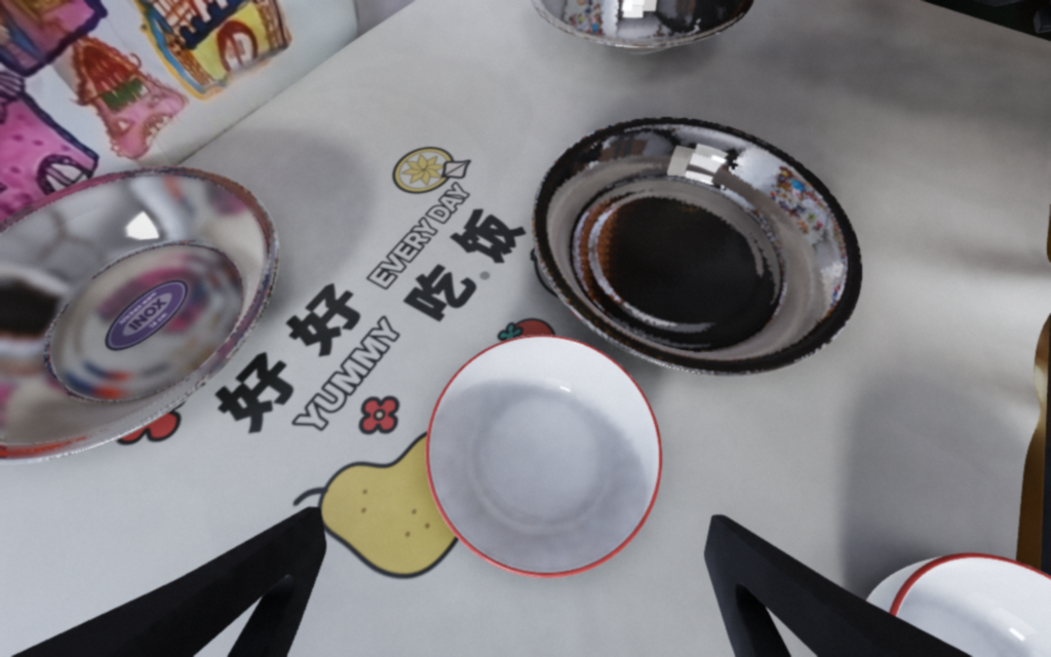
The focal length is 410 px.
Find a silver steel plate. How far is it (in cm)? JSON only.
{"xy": [146, 339], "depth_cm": 19.7}
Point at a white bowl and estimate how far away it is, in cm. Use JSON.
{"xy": [554, 428], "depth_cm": 17.8}
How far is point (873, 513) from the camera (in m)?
0.17
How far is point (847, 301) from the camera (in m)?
0.18
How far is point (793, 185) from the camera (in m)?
0.22
